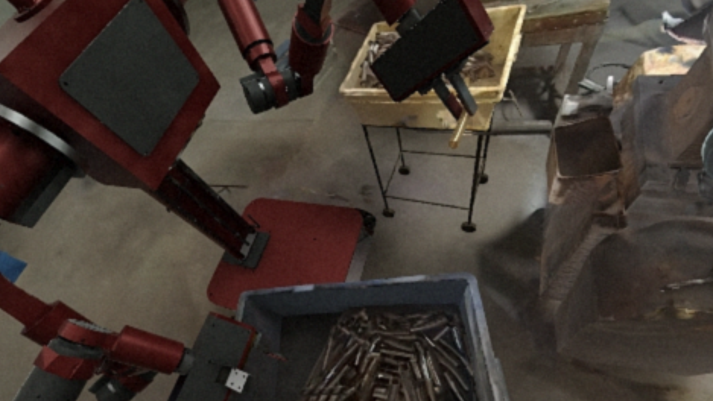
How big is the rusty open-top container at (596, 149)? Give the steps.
True size ≈ 21.3 cm
Edges: (571, 123), (590, 201)
Size in pixels = sqrt((590 - 571)^2 + (201 - 123)^2) = 80 px
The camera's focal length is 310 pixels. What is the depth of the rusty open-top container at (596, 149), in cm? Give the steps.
Distance from the camera = focal length * true size / size in pixels = 310 * 21.3 / 80 = 82.5 cm
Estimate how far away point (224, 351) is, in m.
0.483
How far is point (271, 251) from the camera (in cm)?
133.3
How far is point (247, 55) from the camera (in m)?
0.659
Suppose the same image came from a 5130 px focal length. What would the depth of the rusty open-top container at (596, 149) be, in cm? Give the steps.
Distance from the camera = focal length * true size / size in pixels = 5130 * 21.3 / 80 = 1365.9 cm
